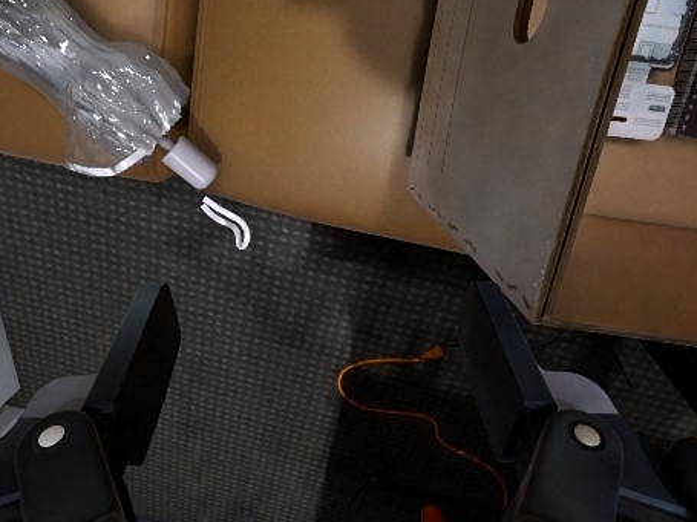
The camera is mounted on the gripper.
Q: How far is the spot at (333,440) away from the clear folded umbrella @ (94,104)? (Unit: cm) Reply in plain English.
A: 120.8 cm or so.
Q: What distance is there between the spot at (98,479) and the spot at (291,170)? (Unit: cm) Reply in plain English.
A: About 43.7 cm.
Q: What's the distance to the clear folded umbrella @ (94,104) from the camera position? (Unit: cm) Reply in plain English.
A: Close to 39.2 cm.
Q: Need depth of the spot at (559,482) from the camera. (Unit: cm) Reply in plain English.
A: The spot at (559,482) sits about 7.2 cm away.
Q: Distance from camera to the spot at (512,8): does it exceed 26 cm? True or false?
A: false
